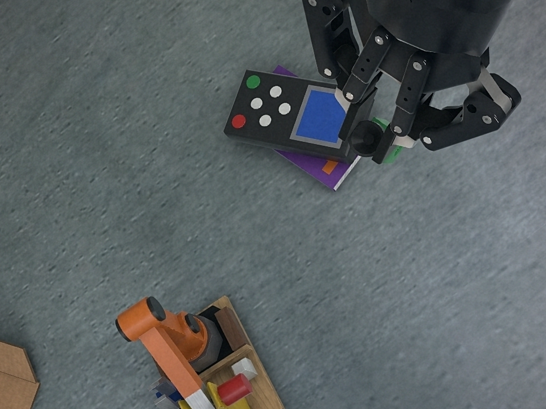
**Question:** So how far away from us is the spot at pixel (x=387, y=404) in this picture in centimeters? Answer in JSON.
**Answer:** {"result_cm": 70.3}

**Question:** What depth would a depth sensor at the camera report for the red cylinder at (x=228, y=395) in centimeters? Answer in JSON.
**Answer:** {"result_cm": 68.1}

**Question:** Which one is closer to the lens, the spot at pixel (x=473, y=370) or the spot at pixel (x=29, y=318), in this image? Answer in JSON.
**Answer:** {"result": "spot at pixel (x=473, y=370)"}

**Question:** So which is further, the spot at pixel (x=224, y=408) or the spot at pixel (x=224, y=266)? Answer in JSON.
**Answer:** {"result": "spot at pixel (x=224, y=266)"}

